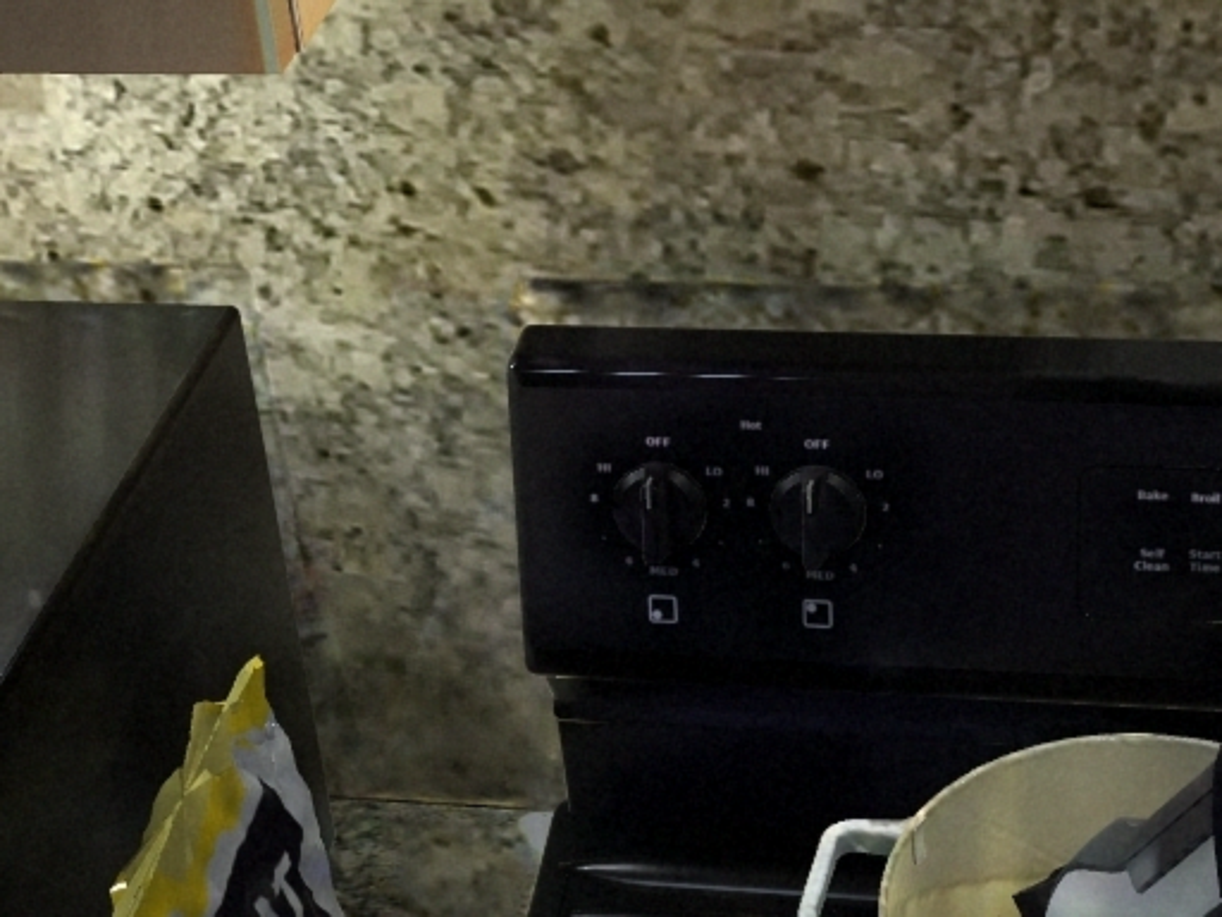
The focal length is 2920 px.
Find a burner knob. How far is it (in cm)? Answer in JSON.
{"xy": [831, 517], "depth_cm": 130.7}
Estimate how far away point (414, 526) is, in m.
1.50
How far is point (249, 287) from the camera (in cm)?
144.5
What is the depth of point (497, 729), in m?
1.57
